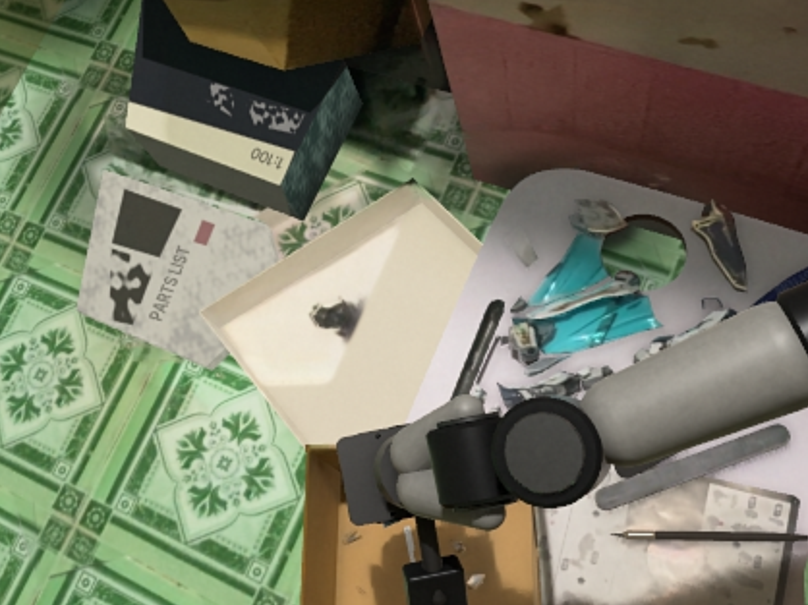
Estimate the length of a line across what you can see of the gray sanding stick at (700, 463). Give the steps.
Real size ≈ 18.4 cm
Endpoints: (595, 502), (788, 431)
Size in pixels = √((788 − 595)² + (502 − 431)²) = 206 px
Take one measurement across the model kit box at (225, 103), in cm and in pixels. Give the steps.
Real size ≈ 31.5 cm
Endpoints: (133, 70), (342, 146)
Size in pixels = √((342 − 133)² + (146 − 70)²) = 222 px
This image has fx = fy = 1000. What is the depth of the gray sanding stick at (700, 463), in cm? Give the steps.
Distance from the camera = focal length × real size / size in pixels = 1000 × 18.4 / 206 = 89.3 cm
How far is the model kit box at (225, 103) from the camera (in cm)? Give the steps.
Distance from the camera = focal length × real size / size in pixels = 1000 × 31.5 / 222 = 141.9 cm
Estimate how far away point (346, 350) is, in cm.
132.3
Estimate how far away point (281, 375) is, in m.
1.334
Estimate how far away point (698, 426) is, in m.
0.550
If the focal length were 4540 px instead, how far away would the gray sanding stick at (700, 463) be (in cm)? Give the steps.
Distance from the camera = focal length × real size / size in pixels = 4540 × 18.4 / 206 = 405.5 cm
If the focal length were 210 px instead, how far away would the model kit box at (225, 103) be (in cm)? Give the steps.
Distance from the camera = focal length × real size / size in pixels = 210 × 31.5 / 222 = 29.8 cm
